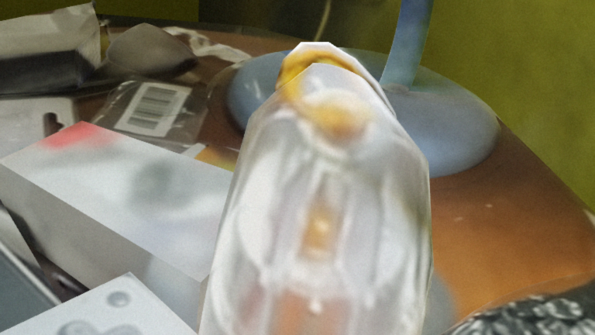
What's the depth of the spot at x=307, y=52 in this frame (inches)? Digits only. 5.4
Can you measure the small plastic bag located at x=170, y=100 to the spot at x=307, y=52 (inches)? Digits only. 9.1
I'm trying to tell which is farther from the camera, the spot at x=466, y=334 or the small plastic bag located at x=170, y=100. small plastic bag located at x=170, y=100
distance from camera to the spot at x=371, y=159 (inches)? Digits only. 5.1
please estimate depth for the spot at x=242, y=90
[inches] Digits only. 14.4
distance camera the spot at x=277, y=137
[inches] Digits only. 5.2
